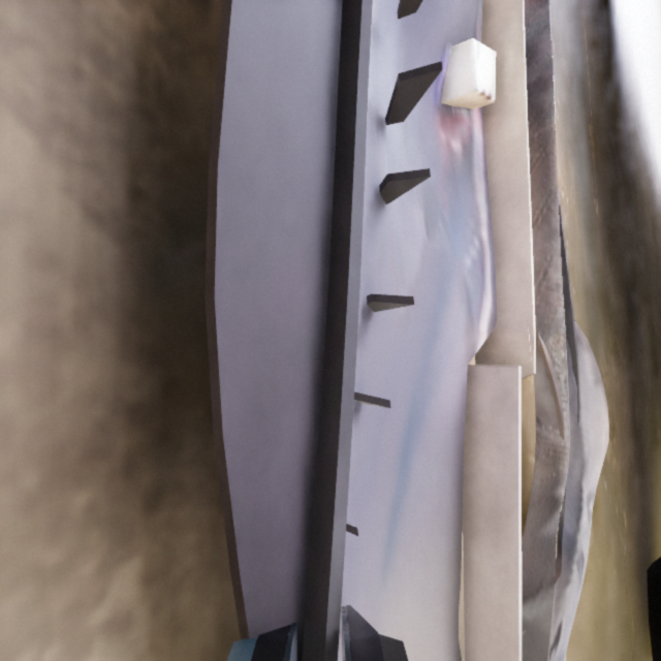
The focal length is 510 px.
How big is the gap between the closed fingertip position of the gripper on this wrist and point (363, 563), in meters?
0.037

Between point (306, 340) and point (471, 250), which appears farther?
point (471, 250)

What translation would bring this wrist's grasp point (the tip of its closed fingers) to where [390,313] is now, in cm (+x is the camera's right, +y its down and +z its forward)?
(2.6, -8.6, 5.6)

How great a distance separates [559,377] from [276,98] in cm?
32.5

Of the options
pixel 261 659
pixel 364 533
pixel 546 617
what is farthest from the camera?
pixel 546 617

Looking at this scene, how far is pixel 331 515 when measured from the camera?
122 millimetres

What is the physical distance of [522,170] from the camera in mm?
278

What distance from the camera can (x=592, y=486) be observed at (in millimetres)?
379

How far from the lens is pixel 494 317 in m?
0.282

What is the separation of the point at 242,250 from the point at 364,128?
0.052 metres

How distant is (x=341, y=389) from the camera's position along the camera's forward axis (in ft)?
0.414

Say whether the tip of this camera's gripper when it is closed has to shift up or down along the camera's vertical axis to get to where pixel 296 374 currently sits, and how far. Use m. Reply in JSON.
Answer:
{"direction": "up", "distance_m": 0.068}

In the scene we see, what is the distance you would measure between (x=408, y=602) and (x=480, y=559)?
0.056 meters

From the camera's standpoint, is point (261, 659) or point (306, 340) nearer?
point (261, 659)

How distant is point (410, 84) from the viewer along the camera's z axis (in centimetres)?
16.7

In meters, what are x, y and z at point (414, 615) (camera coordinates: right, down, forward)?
(0.038, 0.130, 0.233)

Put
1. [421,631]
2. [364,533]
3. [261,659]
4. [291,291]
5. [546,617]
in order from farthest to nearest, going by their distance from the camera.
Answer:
[546,617]
[421,631]
[364,533]
[291,291]
[261,659]

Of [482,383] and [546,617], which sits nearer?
[482,383]

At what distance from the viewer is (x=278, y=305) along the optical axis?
0.396 ft

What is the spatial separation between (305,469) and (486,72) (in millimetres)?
244

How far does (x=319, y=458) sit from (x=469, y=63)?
235 millimetres

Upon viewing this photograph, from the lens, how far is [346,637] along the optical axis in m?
0.110

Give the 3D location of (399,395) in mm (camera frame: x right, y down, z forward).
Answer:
(29, 27, 214)

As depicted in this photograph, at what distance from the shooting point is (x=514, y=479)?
0.252 metres

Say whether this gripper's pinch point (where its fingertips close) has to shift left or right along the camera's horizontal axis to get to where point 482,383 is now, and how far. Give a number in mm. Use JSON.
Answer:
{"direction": "right", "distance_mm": 83}

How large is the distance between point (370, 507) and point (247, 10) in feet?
0.514

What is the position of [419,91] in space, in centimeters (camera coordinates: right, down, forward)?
(3.0, -7.9, 16.9)
